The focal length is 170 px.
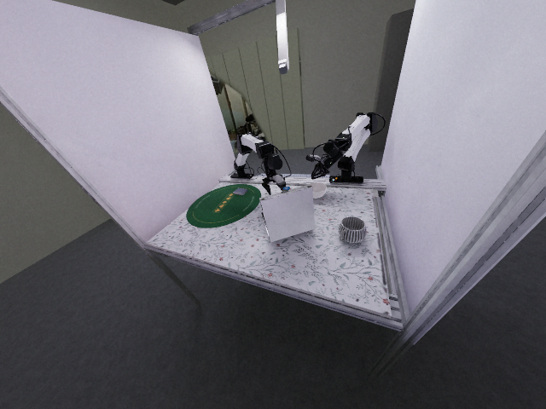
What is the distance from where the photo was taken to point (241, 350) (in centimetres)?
105.6

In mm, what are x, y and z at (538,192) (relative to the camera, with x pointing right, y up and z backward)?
(298, 14, -186)

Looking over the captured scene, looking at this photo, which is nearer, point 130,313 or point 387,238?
point 387,238

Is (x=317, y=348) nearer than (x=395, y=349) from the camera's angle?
No

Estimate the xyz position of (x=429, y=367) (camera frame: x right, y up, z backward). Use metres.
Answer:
(0.823, -0.858, -0.871)

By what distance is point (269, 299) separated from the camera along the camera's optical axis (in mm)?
1289

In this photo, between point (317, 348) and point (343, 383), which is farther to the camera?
point (317, 348)

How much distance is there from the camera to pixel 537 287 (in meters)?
1.076

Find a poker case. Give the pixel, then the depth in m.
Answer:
(289, 207), 0.645 m

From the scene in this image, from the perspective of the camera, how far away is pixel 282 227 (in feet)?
2.239

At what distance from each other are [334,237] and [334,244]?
4.3cm

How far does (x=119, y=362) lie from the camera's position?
111.0cm

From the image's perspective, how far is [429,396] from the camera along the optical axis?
79.6 cm

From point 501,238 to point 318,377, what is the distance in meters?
1.125

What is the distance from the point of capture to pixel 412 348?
938mm

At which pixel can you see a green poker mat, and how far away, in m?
(205, 215), 1.017 m

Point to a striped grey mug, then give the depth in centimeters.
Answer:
[346,230], 64.5 centimeters

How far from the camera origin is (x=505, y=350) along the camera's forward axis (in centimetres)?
87.6

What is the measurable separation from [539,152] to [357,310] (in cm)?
49.1

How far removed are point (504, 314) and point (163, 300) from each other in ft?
7.799
